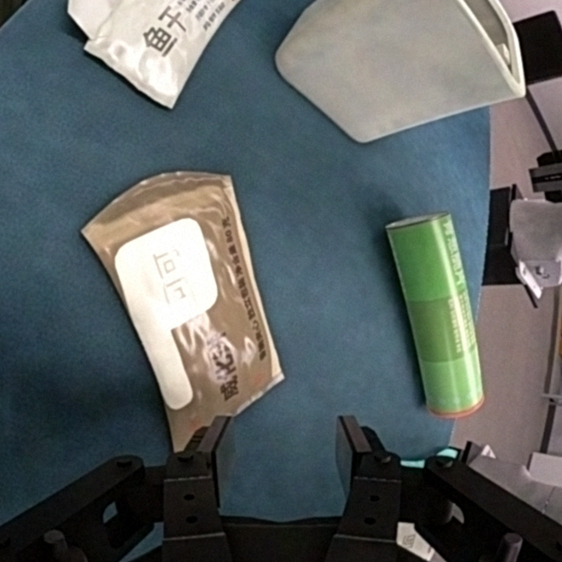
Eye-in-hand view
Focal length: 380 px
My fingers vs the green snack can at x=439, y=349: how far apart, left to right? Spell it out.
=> Fifteen centimetres right
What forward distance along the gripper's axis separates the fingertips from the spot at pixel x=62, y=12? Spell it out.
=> Six centimetres
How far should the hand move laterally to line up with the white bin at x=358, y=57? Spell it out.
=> Six centimetres right
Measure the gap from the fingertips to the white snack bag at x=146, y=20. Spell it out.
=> Twenty-eight centimetres
